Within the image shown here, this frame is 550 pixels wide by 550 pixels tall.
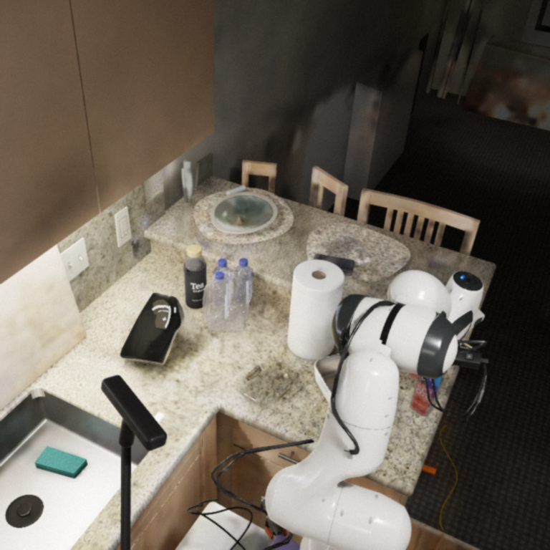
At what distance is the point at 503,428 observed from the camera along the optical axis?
289.3 cm

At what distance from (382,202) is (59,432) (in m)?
1.351

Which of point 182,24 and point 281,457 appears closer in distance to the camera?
point 182,24

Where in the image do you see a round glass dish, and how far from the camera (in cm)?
[248,207], 234.7 cm

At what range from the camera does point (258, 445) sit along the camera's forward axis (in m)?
1.850

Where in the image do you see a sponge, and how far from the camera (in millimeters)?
(63,461), 1746 millimeters

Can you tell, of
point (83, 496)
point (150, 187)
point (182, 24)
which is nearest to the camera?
point (182, 24)

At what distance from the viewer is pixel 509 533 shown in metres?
2.485

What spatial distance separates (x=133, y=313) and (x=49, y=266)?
0.366 meters

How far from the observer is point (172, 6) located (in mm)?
1473

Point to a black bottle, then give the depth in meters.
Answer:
[195,288], 2.027 meters

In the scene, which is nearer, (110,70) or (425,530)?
(110,70)

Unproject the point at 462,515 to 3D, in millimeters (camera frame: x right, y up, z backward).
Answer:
(757, -974, -2533)

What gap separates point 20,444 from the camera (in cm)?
180.9

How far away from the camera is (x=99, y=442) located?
71.28 inches

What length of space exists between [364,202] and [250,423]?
0.996m

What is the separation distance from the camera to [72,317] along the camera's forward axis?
1.885 meters

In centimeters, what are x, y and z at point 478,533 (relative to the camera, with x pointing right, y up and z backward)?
(80.6, -102.1, -247.8)

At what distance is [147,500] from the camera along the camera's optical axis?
153.9 centimetres

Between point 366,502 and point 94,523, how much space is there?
0.747m

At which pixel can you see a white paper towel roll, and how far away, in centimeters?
[313,301], 178.5 centimeters
